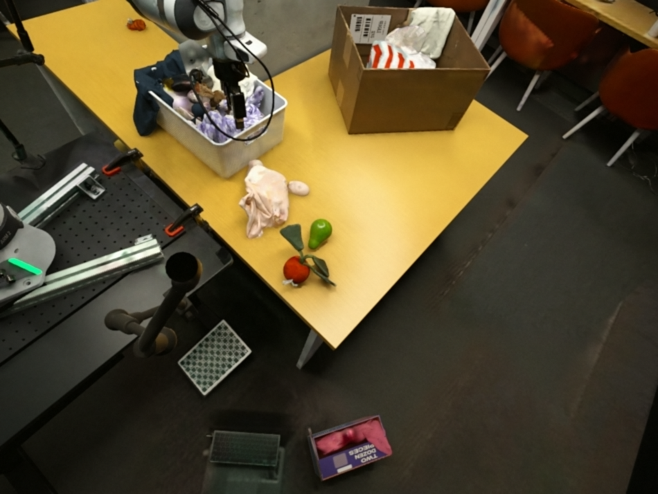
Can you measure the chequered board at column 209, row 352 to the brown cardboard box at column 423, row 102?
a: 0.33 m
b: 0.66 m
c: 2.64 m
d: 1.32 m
d
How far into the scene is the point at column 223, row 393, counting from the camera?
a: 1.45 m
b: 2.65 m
a
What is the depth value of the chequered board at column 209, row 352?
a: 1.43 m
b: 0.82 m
a
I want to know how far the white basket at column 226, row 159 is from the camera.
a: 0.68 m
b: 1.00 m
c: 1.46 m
b
